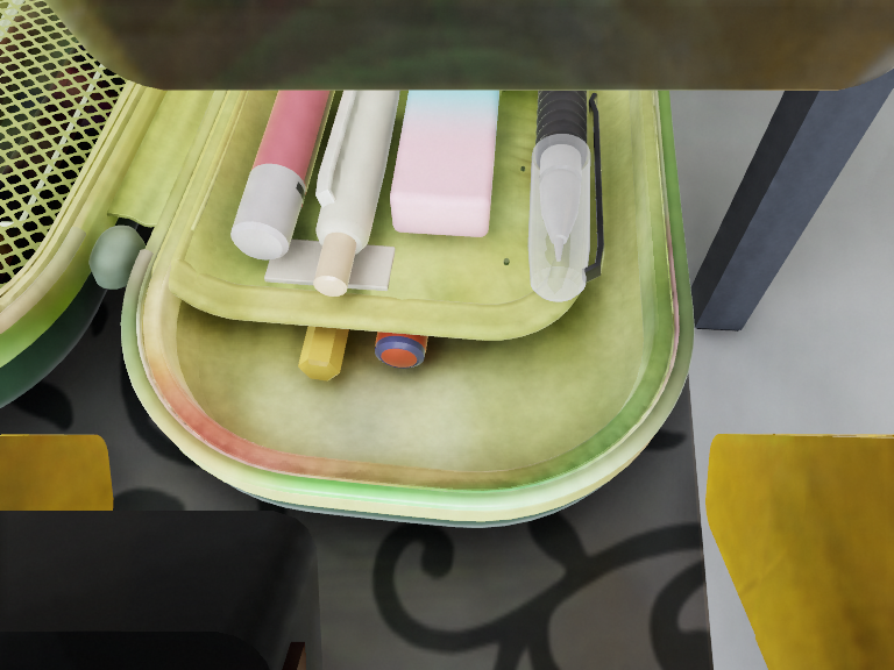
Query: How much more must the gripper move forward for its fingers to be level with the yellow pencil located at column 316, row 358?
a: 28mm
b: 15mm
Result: a
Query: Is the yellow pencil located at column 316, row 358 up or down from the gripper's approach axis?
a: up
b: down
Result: a
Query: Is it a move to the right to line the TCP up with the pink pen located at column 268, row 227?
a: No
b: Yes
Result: a
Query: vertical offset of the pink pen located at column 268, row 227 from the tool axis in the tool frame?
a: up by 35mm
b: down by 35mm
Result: a
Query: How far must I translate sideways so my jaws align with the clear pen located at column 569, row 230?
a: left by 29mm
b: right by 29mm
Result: b
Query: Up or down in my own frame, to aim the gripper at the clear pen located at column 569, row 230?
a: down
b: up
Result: b
